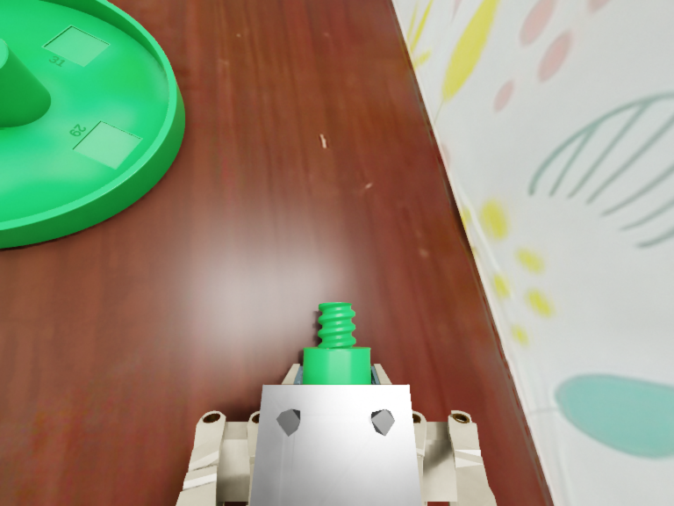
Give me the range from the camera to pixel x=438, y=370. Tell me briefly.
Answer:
I'd say 196 mm.
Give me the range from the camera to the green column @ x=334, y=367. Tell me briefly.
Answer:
I'd say 137 mm.
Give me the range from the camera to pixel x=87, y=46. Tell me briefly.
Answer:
I'd say 195 mm.
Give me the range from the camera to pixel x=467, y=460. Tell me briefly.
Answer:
I'd say 77 mm.
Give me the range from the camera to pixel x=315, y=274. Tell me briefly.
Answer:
I'd say 194 mm.
